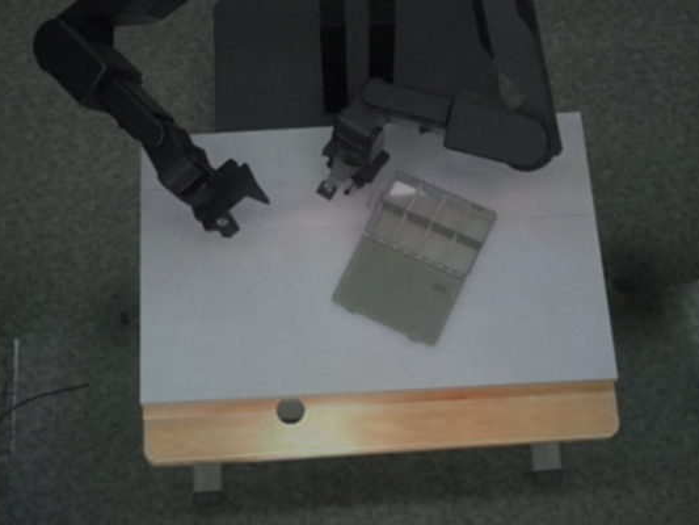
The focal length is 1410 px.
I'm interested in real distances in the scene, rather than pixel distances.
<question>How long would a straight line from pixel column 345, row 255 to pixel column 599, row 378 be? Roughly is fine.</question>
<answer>0.5 m</answer>
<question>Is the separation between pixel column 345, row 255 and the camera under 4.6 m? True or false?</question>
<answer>True</answer>
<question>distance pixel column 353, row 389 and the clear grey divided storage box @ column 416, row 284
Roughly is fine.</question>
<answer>That's roughly 0.2 m.</answer>
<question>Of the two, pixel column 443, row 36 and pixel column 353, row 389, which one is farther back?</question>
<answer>My answer is pixel column 443, row 36.</answer>
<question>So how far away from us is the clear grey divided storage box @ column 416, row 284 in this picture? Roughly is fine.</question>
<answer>The camera is 2.4 m from the clear grey divided storage box @ column 416, row 284.</answer>
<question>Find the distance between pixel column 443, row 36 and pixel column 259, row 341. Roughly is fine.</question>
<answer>It's about 1.0 m.</answer>
